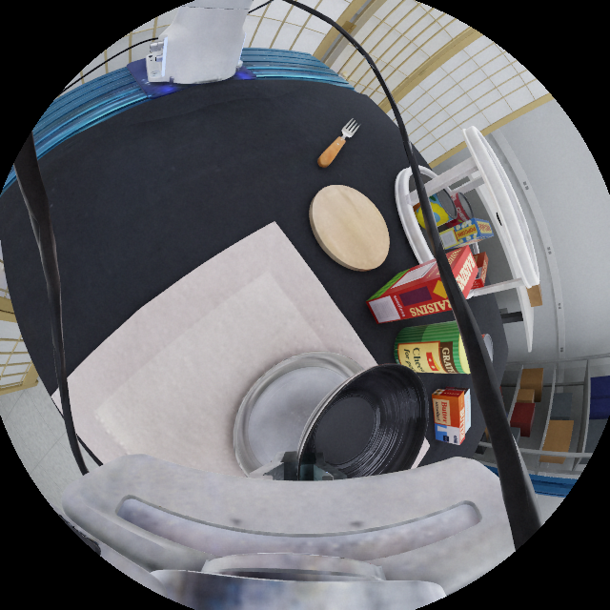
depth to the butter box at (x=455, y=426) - 26.8 centimeters
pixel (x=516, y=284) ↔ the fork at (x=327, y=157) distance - 40.9 centimeters
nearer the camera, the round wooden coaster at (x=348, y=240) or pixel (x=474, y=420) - The round wooden coaster at (x=348, y=240)
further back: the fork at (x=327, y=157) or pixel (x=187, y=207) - The fork at (x=327, y=157)
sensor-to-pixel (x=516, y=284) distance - 28.9 centimeters
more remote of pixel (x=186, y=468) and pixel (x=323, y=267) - Pixel (x=323, y=267)
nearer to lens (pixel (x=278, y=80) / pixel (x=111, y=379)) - Pixel (x=111, y=379)
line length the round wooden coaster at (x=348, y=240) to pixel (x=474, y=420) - 52.7 centimeters
